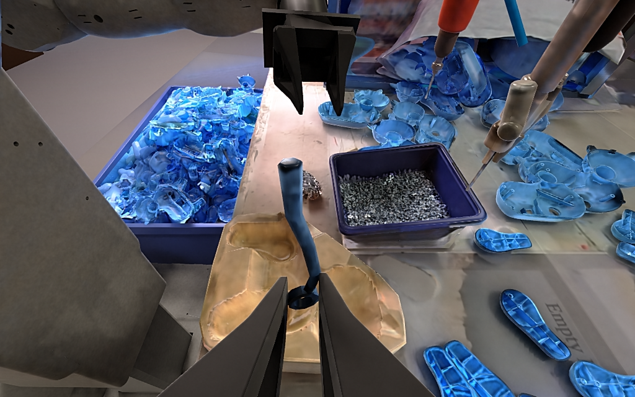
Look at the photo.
If I'm looking through this camera, how far away is the blue lever seen at 293,174? Answer: 69 millimetres
Depth comparison between the blue body shell seen at 368,103 and the dark blue screw box seen at 392,157: which is farther? Answer: The blue body shell
How far off is the blue plastic shell seen at 518,203 from whoever took this picture? Answer: 409 millimetres
